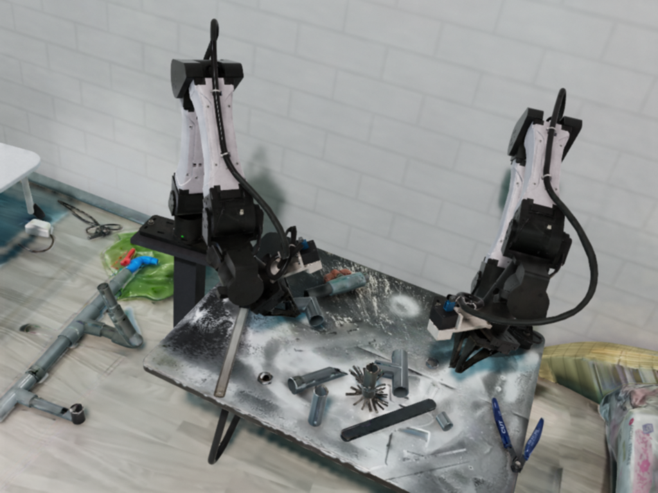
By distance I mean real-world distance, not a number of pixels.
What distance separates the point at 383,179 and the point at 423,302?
1.190 ft

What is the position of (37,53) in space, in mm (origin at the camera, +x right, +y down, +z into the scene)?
(-798, -529, 1685)

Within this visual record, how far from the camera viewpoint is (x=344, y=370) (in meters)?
1.05

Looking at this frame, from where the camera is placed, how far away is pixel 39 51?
5.510 feet

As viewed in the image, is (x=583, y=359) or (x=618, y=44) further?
(x=583, y=359)

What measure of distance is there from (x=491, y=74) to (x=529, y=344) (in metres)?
0.55

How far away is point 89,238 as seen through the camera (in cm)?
170.6

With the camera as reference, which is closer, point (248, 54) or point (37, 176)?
point (248, 54)

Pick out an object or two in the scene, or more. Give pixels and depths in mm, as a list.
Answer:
- fringed grey pipe (370, 379): 965 mm
- grey elbow fitting (311, 312): 1085 mm
- blue handled cutting pliers (504, 433): 978 mm
- white lap table (15, 160): 1479 mm
- long flat black bar (362, 429): 953 mm

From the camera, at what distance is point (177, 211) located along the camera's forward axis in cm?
118.2

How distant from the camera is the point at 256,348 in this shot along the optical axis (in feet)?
3.49

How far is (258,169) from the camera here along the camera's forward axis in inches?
62.72

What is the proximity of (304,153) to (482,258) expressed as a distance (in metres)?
0.50

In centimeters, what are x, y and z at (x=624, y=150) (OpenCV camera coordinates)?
(59.0, -19.2, 122.7)

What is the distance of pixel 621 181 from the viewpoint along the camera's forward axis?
4.131 ft

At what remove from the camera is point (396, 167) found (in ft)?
4.72

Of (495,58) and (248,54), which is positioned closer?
(495,58)

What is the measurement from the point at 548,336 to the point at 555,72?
2.122ft
